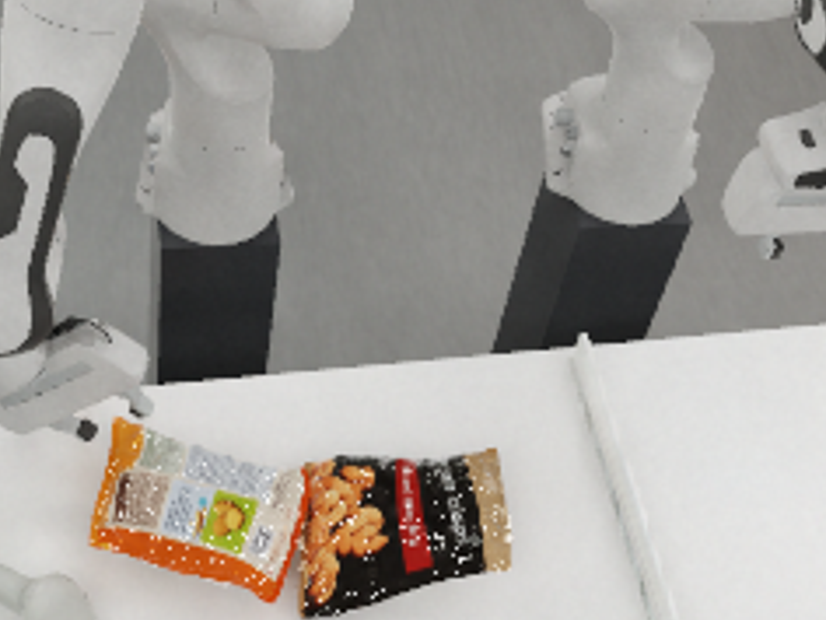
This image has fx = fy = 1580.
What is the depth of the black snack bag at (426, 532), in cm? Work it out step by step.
Physical size: about 20.5 cm
Edge pixels: (301, 538), (510, 529)
Apparent size = sqrt((510 - 301)^2 + (538 - 529)^2) = 209 px
Depth = focal length * physical size / apparent size = 1580 * 20.5 / 209 = 155.0 cm
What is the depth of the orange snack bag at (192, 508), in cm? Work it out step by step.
Physical size: about 19.8 cm
Edge pixels: (102, 484), (296, 537)
Apparent size = sqrt((296 - 102)^2 + (537 - 484)^2) = 201 px
Depth = focal length * physical size / apparent size = 1580 * 19.8 / 201 = 155.6 cm
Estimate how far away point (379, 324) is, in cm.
272.0
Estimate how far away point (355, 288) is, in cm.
276.7
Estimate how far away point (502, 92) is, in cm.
311.3
